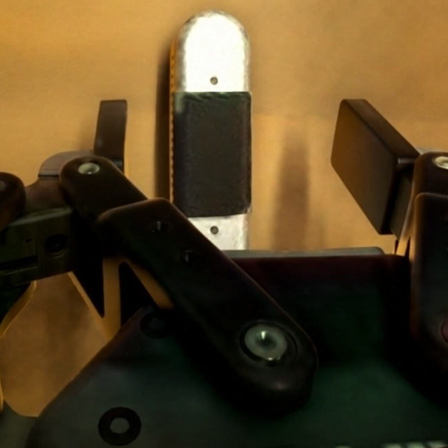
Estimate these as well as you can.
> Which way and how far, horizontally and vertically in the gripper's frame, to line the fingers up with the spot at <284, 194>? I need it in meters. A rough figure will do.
0.02 m right, 0.03 m down
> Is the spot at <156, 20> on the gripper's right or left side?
Left
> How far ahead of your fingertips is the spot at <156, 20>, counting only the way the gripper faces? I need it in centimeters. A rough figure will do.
4 cm
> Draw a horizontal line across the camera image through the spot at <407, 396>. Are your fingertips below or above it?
Above
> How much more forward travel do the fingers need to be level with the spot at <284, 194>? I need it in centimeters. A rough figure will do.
1 cm
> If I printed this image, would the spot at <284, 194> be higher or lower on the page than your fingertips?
Lower
